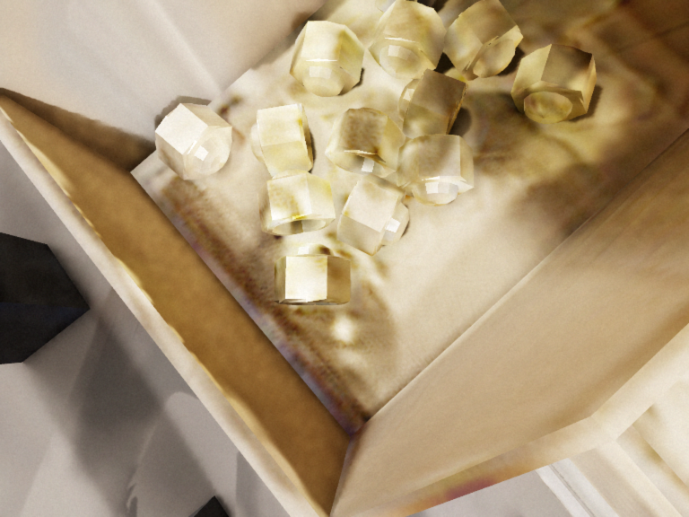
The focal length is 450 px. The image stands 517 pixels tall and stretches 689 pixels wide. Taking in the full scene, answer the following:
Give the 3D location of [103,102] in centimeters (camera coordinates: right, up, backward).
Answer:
(-7.0, 4.5, -13.1)

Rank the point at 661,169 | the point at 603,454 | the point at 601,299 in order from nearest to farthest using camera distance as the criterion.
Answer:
the point at 601,299
the point at 603,454
the point at 661,169

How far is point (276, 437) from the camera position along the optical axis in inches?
3.60

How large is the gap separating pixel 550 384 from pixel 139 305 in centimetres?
7.5

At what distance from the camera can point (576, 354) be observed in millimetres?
58

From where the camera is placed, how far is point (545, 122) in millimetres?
145

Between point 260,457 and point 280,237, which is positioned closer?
point 260,457

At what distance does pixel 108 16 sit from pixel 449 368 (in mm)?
123

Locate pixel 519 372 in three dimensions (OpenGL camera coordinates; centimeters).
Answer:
(2.7, -1.8, -6.9)

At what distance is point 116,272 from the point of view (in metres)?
0.091

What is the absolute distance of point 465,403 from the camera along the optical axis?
7.8cm

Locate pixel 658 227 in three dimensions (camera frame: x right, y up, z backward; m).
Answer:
(0.054, 0.005, -0.077)

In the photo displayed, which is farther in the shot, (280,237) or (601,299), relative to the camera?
(280,237)

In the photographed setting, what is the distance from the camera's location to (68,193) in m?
0.096

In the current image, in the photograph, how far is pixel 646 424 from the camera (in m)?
0.135

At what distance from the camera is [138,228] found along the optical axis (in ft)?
0.393

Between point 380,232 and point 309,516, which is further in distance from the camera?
point 380,232

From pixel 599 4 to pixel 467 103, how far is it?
5.8cm

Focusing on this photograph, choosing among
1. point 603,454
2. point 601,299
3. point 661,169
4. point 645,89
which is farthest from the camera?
point 645,89

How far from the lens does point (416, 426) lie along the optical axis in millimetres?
90

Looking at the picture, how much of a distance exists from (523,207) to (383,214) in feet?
0.165

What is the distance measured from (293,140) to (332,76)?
2.7 cm

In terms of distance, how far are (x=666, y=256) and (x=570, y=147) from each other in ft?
0.327
